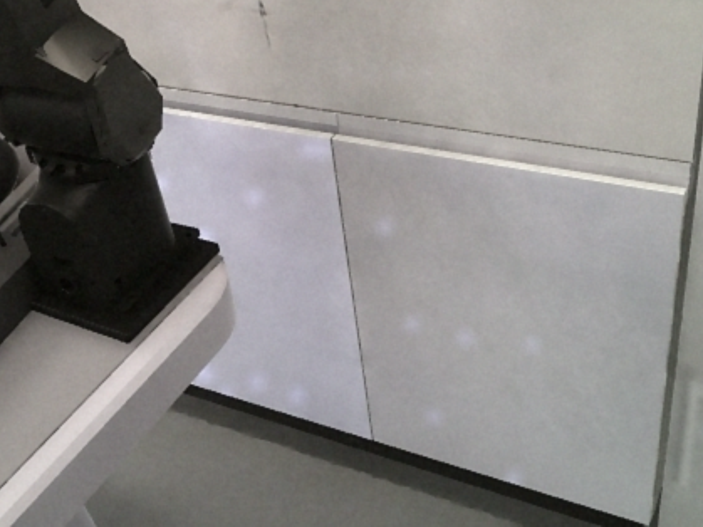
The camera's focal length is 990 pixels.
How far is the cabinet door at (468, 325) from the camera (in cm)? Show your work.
Real size ≈ 37.1 cm
Endpoints: (356, 308), (667, 356)
Apparent size = √((667 - 356)² + (356 - 308)²) = 315 px
Distance = focal length × real size / apparent size = 990 × 37.1 / 315 = 116.6 cm
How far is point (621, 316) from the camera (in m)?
1.053
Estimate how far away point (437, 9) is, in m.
0.960
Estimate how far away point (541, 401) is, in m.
1.186
